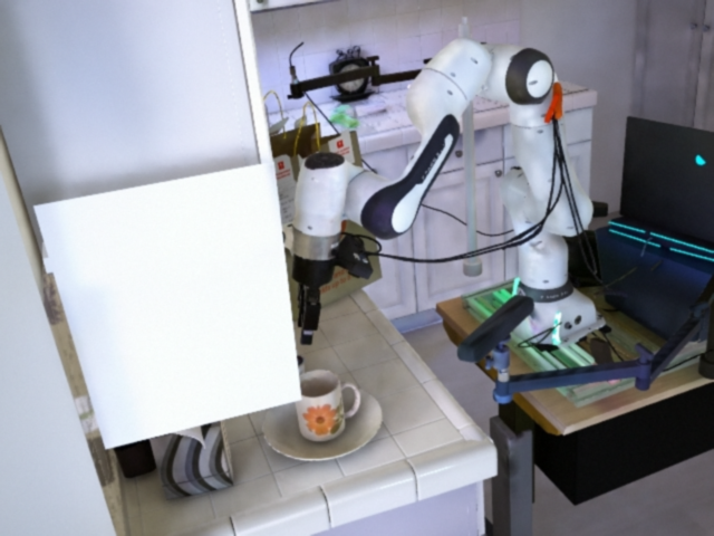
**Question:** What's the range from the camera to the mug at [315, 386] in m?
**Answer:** 1.40

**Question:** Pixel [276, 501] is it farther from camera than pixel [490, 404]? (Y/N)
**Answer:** N

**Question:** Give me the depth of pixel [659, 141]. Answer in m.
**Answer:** 1.78

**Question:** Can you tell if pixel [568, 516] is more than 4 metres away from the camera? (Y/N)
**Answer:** N

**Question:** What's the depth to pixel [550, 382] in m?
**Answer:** 1.22

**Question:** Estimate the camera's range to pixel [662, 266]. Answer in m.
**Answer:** 1.80

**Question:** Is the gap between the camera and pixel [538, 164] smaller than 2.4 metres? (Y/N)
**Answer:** Y

